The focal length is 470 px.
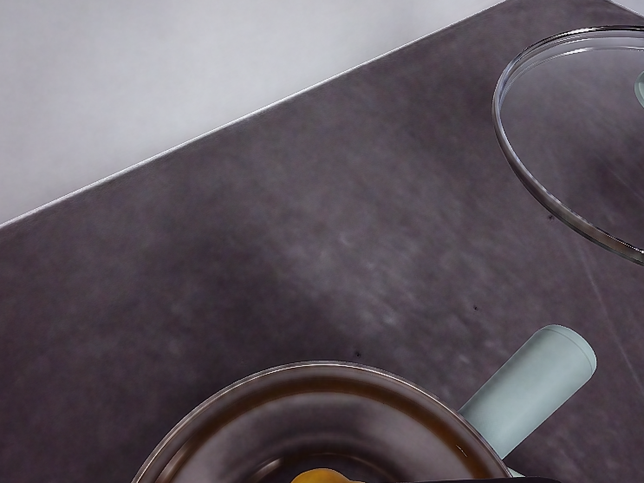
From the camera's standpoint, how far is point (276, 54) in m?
0.492

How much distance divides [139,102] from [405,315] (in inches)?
12.03

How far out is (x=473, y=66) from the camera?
1.860 feet

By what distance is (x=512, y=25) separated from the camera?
61.8 centimetres

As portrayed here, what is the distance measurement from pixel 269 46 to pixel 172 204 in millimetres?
188

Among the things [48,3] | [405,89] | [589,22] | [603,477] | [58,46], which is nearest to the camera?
[603,477]

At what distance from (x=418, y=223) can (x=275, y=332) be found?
0.536ft

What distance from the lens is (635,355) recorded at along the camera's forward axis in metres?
0.353

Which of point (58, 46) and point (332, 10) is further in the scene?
point (332, 10)

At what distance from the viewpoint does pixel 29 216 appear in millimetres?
440

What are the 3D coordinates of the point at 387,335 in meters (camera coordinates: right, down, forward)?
(0.051, 0.072, 0.365)

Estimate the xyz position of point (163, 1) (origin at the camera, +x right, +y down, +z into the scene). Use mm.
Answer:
(-130, -197, 388)

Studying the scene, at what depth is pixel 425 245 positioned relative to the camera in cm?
41.4

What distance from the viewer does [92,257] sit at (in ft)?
1.352

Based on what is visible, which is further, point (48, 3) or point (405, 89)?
point (405, 89)

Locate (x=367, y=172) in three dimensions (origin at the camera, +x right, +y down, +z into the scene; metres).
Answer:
(0.044, -0.068, 0.467)

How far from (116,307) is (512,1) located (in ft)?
2.093

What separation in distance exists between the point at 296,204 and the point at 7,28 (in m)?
0.256

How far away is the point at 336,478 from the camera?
168 millimetres

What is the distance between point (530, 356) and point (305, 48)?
40.4cm

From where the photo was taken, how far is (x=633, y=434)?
320 millimetres

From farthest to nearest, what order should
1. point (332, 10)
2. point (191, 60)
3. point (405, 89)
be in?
1. point (405, 89)
2. point (332, 10)
3. point (191, 60)
